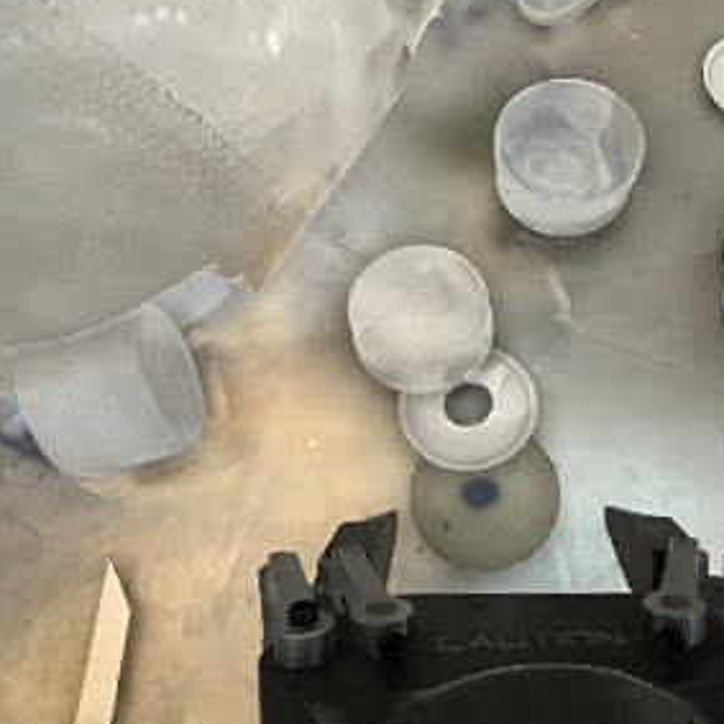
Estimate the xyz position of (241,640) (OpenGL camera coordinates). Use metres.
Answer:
(-0.039, -0.101, -0.248)

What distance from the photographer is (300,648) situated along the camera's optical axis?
0.111m

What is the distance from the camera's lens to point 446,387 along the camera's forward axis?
0.261 m

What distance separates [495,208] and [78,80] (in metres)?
0.186

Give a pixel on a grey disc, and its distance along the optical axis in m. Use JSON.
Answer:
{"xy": [525, 487], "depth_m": 0.244}

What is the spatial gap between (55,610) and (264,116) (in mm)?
192

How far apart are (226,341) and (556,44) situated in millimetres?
211

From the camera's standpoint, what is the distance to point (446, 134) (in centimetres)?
31.2

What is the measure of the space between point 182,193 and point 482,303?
110 millimetres

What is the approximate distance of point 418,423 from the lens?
0.850 feet

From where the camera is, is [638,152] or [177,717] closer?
[177,717]

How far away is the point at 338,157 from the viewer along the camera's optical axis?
0.835 feet

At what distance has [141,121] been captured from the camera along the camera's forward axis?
0.164 m

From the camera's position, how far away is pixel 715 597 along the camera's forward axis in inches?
5.57

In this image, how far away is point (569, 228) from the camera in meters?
0.274

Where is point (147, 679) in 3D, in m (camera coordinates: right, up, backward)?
(-0.071, -0.113, -0.250)
